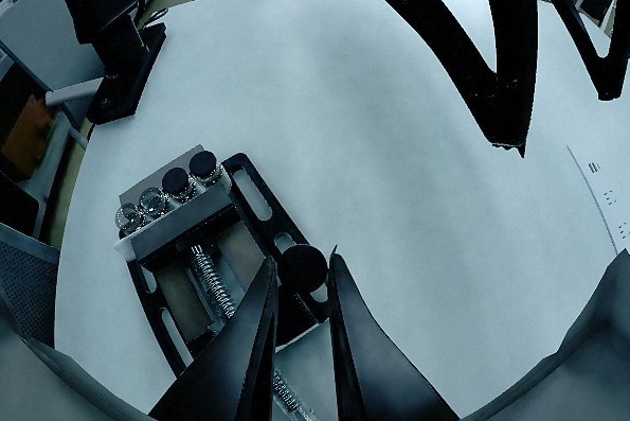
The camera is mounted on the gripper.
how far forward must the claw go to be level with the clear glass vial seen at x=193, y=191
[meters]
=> 0.074
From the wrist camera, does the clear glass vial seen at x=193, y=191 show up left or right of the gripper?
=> left
